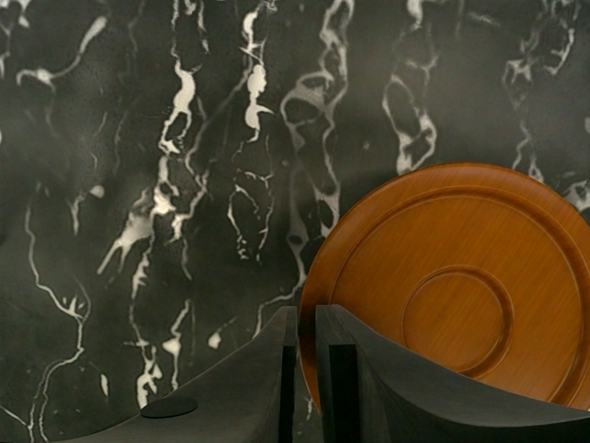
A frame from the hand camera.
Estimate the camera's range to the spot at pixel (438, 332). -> Roughly 0.129 m.
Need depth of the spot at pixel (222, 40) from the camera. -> Roughly 0.168 m.
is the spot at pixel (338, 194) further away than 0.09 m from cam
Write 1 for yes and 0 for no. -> 1
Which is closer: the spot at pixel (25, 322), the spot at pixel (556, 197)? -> The spot at pixel (556, 197).
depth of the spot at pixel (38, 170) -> Roughly 0.173 m.
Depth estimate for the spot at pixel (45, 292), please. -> Roughly 0.177 m.
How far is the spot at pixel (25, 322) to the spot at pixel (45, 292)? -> Roughly 0.019 m.
